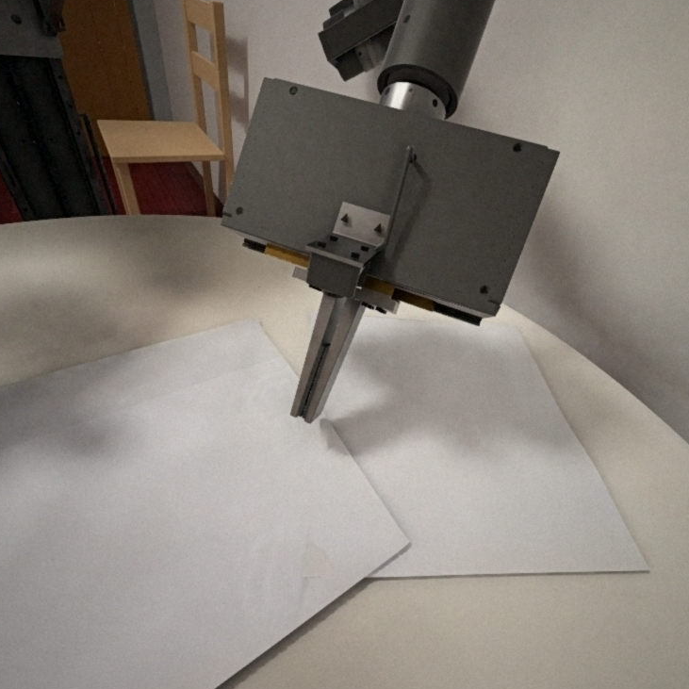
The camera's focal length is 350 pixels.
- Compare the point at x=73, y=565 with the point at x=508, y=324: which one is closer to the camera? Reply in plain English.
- Between the point at x=73, y=565 and the point at x=508, y=324, the one more in the foreground is the point at x=73, y=565.
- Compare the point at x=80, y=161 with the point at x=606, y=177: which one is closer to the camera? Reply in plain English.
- Between the point at x=80, y=161 and the point at x=606, y=177, the one more in the foreground is the point at x=606, y=177.
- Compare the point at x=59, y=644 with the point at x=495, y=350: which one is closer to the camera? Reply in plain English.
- Between the point at x=59, y=644 and the point at x=495, y=350, the one more in the foreground is the point at x=59, y=644.
